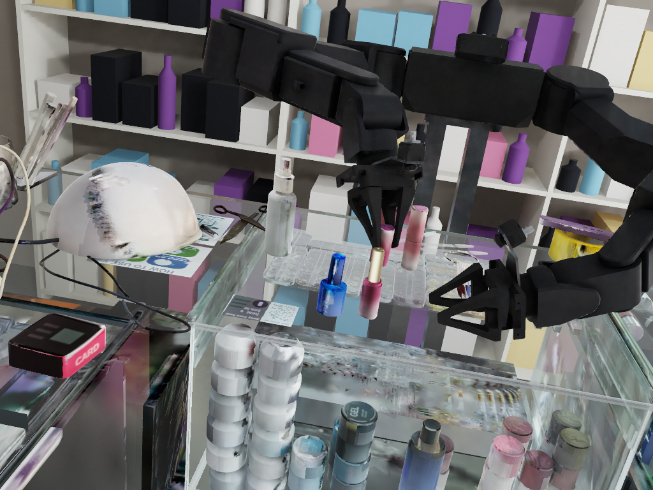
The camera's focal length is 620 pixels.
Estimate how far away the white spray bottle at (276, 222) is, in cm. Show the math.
Actual size ≈ 4.2 cm
Edges: (265, 222), (293, 224)
Size in the image = √((293 - 265)² + (224 - 222)²) = 28 px
Depth = focal length · actual size / size in the image = 620 · 4.2 / 28 = 93.0 cm
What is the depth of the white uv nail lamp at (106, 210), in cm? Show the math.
Actual size ≈ 20.4 cm
Edges: (51, 210), (194, 210)
Size in the image = 194 - 51 = 143 px
Depth = focal length · actual size / size in the image = 620 · 20.4 / 143 = 88.4 cm
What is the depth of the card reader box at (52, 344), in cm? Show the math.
Actual size ≈ 8.1 cm
Edges: (15, 335), (96, 355)
Size in the image = √((96 - 15)² + (355 - 335)²) = 83 px
Depth = focal length · actual size / size in the image = 620 · 8.1 / 83 = 60.5 cm
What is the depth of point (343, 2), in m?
2.144
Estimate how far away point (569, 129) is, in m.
1.167
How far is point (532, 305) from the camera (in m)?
0.772
